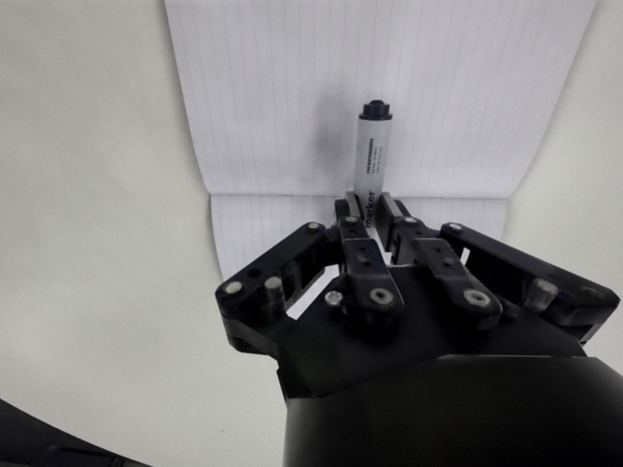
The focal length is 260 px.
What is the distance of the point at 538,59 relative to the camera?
146mm

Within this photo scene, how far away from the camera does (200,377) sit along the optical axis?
330mm

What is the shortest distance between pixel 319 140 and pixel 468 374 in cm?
15.4

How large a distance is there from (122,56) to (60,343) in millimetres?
328

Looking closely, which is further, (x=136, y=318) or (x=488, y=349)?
(x=136, y=318)

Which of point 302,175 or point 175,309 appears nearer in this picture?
point 302,175

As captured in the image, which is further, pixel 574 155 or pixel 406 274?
pixel 574 155

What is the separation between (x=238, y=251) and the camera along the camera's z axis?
8.33 inches

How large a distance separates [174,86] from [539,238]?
29.9 cm

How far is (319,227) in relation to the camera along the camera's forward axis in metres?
0.118

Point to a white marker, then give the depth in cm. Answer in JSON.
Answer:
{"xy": [375, 128], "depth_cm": 13.0}

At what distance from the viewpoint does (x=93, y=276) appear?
0.812ft

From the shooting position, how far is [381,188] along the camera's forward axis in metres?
0.151

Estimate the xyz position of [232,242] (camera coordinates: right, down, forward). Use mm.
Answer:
(-63, 8, 208)

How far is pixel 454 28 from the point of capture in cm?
14.0

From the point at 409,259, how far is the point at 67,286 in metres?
0.321

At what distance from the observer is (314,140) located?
0.549ft

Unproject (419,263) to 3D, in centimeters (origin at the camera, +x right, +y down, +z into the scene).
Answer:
(3.9, 1.1, 9.5)
